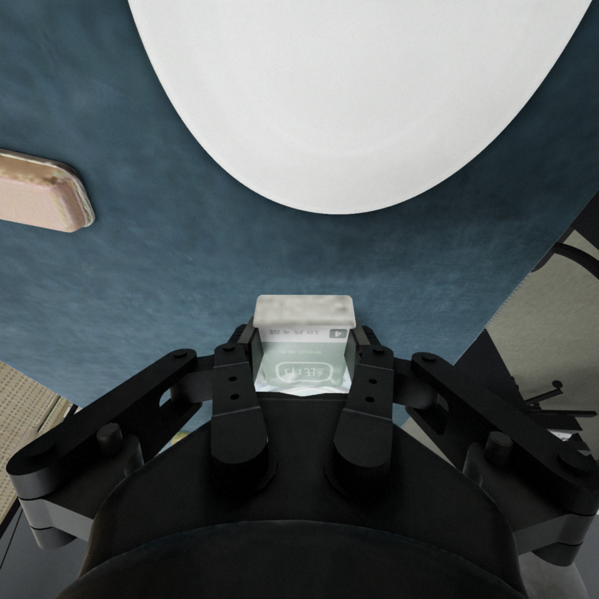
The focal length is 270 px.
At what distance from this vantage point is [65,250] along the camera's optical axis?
25.7 cm

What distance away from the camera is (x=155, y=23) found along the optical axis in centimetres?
12.9

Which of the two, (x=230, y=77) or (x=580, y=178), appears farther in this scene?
(x=580, y=178)

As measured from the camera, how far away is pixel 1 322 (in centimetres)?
35.0

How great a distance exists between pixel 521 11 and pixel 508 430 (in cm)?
18.7

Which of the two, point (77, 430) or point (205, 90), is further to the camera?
point (205, 90)

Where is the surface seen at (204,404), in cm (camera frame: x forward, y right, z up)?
(54.5, -19.2, -21.3)

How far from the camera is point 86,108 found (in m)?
0.170

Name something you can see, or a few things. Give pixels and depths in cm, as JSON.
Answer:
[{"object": "pink long case", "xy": [40, 207], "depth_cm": 19.6}]

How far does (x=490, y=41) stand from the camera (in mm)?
137

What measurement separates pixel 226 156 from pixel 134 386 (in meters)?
0.147

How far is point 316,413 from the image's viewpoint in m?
0.078

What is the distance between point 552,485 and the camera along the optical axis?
0.060 m

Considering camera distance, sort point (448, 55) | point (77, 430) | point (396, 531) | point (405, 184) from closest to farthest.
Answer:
point (396, 531) < point (77, 430) < point (448, 55) < point (405, 184)

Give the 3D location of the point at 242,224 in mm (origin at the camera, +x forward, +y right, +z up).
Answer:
(230, -49, 64)

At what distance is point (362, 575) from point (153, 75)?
0.224 m

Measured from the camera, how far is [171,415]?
103 mm
